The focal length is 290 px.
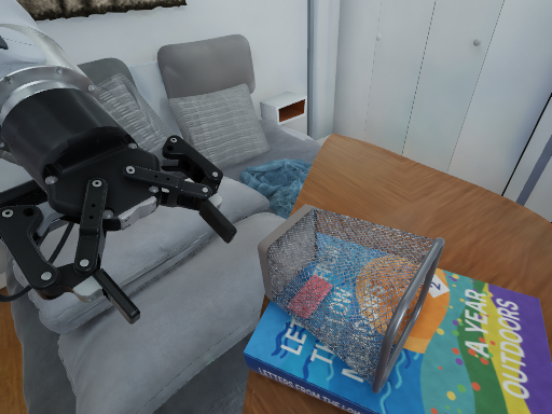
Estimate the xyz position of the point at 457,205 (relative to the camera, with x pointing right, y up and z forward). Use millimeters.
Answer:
(291, 3, 463)

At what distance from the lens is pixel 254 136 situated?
5.409 ft

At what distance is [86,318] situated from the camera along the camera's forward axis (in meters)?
0.66

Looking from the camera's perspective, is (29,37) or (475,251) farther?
(475,251)

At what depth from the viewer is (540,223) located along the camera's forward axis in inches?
16.54

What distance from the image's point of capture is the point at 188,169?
0.883 feet

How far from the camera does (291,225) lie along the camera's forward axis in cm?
25.8

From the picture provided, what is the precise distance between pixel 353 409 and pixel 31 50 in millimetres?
354

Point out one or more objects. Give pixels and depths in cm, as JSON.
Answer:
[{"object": "patterned pillow", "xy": [221, 113], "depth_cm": 155.9}, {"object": "mesh pencil holder", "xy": [276, 238], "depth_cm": 24.6}]

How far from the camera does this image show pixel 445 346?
250 millimetres

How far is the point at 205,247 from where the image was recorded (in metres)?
0.86

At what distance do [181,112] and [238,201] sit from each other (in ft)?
2.58

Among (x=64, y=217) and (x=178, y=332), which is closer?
(x=64, y=217)

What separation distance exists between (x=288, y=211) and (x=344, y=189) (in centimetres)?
63.9

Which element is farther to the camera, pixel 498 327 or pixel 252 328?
pixel 252 328

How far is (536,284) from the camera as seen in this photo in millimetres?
341

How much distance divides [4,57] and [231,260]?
0.65 metres

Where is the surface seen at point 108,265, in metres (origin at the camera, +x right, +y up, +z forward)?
(-0.408, -0.143, 0.703)
